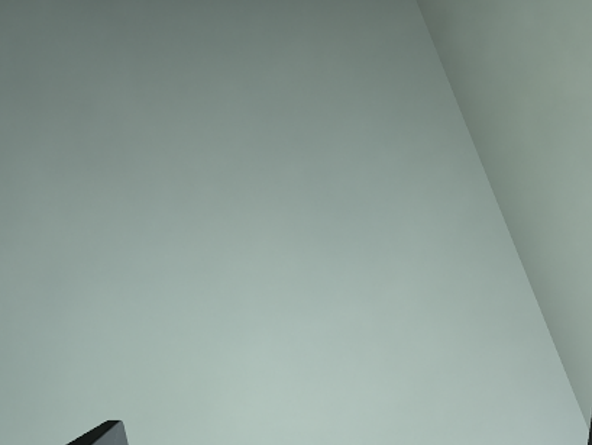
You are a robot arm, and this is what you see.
How far away from the viewer does pixel (225, 294) sit? Report lengths in feet. Return JSON. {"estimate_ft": 4.5}
What's the distance from my viewpoint to pixel (579, 135)? Report lengths in feet. Return JSON. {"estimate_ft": 4.7}
Pixel (249, 183) further away than pixel (161, 332)? Return JSON. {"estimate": true}
Next, the distance between pixel (225, 294) and pixel (119, 150). Report lengths in feet. Return JSON. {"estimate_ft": 1.4}
Taking 1.9 ft as the threshold, is pixel (102, 206) beyond it from the camera? Return JSON. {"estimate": true}
